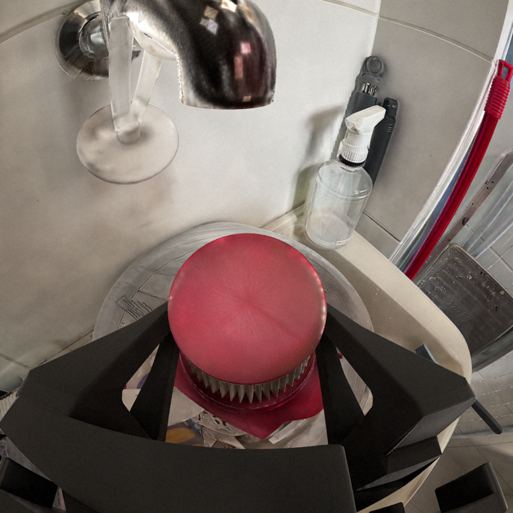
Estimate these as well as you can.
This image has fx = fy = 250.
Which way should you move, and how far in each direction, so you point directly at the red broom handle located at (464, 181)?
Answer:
Right 0.308 metres; up 0.041 metres.
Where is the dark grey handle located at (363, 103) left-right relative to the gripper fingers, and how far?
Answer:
Right 0.156 metres.
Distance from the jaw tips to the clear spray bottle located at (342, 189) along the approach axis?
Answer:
Around 0.205 metres.
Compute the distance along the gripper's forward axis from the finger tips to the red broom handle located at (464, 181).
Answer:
Around 0.196 metres.
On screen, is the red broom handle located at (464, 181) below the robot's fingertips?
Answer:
No.
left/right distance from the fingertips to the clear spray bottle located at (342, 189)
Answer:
Right 0.112 metres.
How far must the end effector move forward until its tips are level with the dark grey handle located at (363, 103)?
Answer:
Around 0.263 metres.
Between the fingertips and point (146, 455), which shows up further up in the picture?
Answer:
The fingertips.
